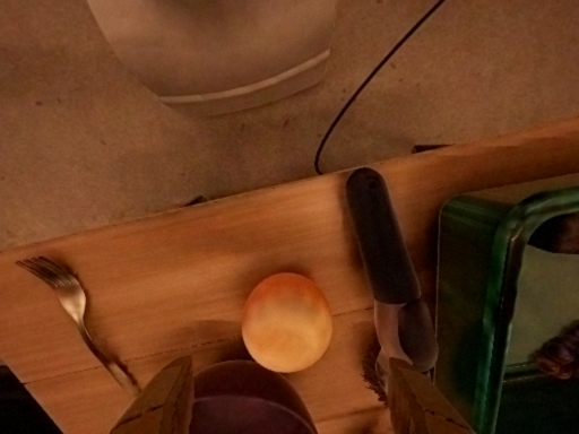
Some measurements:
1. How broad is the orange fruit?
Around 0.067 m, I'd say.
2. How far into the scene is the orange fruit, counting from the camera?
Estimated at 0.144 m.
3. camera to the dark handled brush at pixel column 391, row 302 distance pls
Estimated at 0.152 m.
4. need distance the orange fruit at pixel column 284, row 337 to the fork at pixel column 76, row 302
approx 0.200 m
